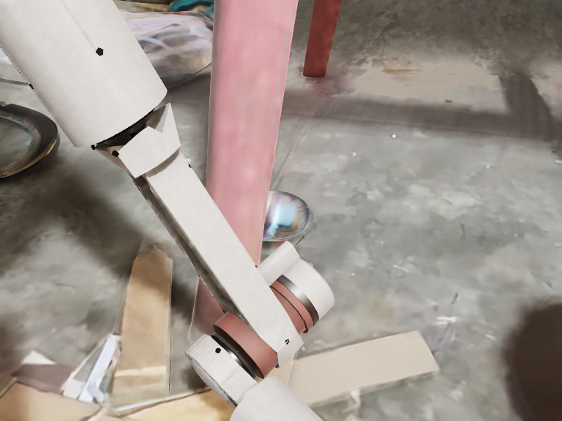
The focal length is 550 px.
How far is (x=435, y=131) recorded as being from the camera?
86.6cm

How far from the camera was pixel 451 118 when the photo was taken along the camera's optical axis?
90.2cm

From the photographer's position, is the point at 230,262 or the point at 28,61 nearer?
the point at 28,61

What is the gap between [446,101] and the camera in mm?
953

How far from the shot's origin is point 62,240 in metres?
0.631

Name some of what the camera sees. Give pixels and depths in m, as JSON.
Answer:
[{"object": "cardboard strip", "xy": [147, 346], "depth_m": 0.505}, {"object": "narrow whitish scrap", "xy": [91, 392], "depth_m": 0.458}]

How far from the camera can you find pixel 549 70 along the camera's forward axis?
108.0cm

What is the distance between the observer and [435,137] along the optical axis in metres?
0.850

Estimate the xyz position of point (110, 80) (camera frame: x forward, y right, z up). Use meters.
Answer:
(0.238, -0.075, 0.057)

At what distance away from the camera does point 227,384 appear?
1.022ft

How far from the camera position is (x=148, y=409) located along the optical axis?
0.445 metres

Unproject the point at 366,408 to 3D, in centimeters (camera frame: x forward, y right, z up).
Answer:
(46.5, 7.3, -16.9)

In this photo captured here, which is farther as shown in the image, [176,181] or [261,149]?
[261,149]

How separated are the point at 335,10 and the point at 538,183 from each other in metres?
0.460

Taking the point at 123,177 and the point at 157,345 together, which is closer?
the point at 157,345

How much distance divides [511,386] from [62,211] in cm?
53.5

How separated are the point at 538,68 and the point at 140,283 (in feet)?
2.993

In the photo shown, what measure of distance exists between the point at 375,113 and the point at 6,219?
0.577 m
